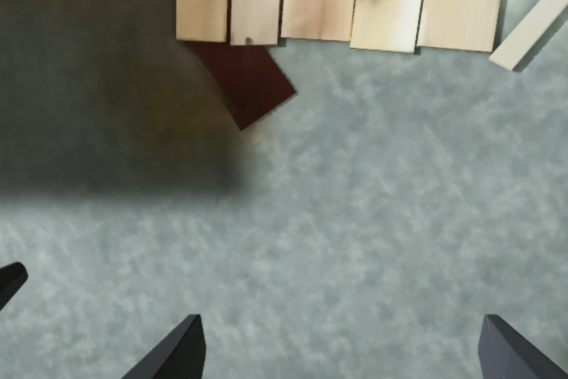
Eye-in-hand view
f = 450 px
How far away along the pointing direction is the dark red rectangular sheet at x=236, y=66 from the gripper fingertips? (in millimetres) Roughly 361 millimeters.
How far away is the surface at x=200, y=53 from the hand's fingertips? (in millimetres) Roughly 396 millimeters.
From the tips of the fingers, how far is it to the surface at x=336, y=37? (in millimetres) Roughly 354 millimeters.
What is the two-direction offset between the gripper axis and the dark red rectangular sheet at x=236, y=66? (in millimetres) Left: 99 millimeters, then down: 29 millimeters.
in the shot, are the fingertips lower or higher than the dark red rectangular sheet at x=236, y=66 Lower.
